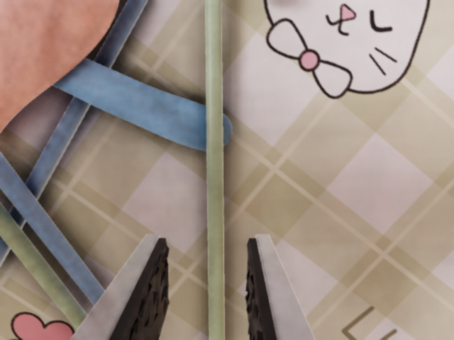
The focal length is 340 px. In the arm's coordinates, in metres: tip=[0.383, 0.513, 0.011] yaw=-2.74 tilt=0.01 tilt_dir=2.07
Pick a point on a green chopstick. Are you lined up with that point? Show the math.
Green chopstick: pixel (212, 132)
Going straight down, the gripper lands at: (212, 225)
Error right in the picture ≈ 0.000 m
Error up in the picture ≈ 0.038 m
Picture right, in the arm's axes = (cos(yaw), sin(yaw)) = (cos(-2.74), sin(-2.74)) = (-0.920, -0.391)
Picture up, in the arm's axes = (-sin(yaw), cos(yaw)) = (0.391, -0.920)
Move = error right × picture right + error up × picture up = 0.000 × (-0.920, -0.391) + 0.038 × (0.391, -0.920) = (0.015, -0.035) m
Goal = tip + move = (0.383, 0.513) + (0.015, -0.035) = (0.398, 0.478) m
Length of the move = √(0.015² + (-0.035)²) = 0.038 m
Lined up (within 0.02 m)? 0.038 ≥ 0.02, so no
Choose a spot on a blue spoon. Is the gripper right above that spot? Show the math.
Blue spoon: pixel (109, 94)
Going straight down, the gripper lands at: (212, 225)
Error right in the picture ≈ -0.037 m
Error up in the picture ≈ 0.051 m
Picture right, in the arm's axes = (cos(yaw), sin(yaw)) = (cos(-2.74), sin(-2.74)) = (-0.920, -0.391)
Picture up, in the arm's axes = (-sin(yaw), cos(yaw)) = (0.391, -0.920)
Move = error right × picture right + error up × picture up = -0.037 × (-0.920, -0.391) + 0.051 × (0.391, -0.920) = (0.054, -0.032) m
Goal = tip + move = (0.383, 0.513) + (0.054, -0.032) = (0.437, 0.481) m
Length of the move = √(0.054² + (-0.032)²) = 0.063 m
Lined up (within 0.02 m)? 0.063 ≥ 0.02, so no
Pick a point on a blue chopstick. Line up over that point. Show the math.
Blue chopstick: pixel (54, 243)
Going straight down, the gripper lands at: (212, 225)
Error right in the picture ≈ -0.065 m
Error up in the picture ≈ -0.008 m
Picture right, in the arm's axes = (cos(yaw), sin(yaw)) = (cos(-2.74), sin(-2.74)) = (-0.920, -0.391)
Picture up, in the arm's axes = (-sin(yaw), cos(yaw)) = (0.391, -0.920)
Move = error right × picture right + error up × picture up = -0.065 × (-0.920, -0.391) + (-0.008) × (0.391, -0.920) = (0.057, 0.033) m
Goal = tip + move = (0.383, 0.513) + (0.057, 0.033) = (0.440, 0.546) m
Length of the move = √(0.057² + 0.033²) = 0.066 m
Already lined up (within 0.02 m)? 0.066 ≥ 0.02, so no
